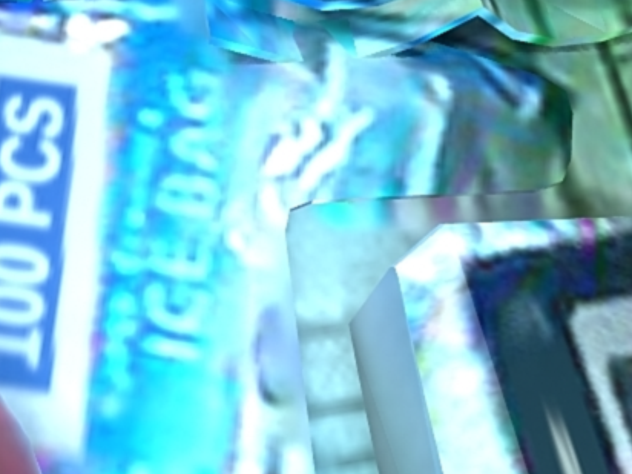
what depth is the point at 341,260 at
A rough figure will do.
21 cm
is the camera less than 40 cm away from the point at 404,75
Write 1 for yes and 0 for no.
1
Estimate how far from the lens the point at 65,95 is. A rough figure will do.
20 cm
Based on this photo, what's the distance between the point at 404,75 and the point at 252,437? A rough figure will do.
8 cm
